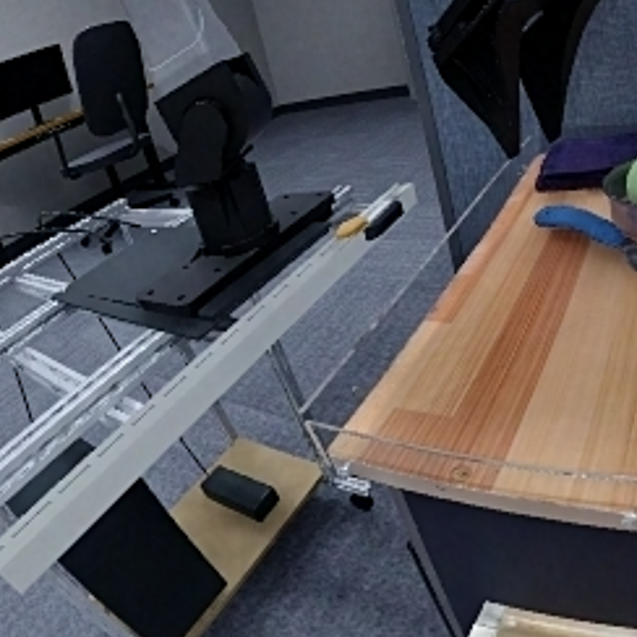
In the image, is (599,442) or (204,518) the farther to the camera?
(204,518)

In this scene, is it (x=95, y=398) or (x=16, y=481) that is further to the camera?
(x=95, y=398)

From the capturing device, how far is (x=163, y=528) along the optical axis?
679 millimetres

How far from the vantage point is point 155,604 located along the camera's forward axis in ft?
2.192

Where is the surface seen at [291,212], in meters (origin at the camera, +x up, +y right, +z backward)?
(0.093, -0.025, -0.474)

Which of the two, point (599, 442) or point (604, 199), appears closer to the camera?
point (599, 442)

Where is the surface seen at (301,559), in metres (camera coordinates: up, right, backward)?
(-0.422, -0.043, -0.886)

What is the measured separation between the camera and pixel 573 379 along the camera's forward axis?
8.90 inches

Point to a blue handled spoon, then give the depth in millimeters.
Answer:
(633,251), 282 millimeters

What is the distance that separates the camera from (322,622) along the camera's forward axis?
769 mm

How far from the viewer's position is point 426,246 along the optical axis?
1.739 metres

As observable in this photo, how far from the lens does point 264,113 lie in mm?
398

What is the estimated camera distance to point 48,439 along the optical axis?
0.319 m

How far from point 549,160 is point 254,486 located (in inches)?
28.04

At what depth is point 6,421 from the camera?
1544 mm

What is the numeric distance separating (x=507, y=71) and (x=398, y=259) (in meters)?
1.455

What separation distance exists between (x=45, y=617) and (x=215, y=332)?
0.896m

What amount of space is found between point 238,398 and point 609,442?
1.206 meters
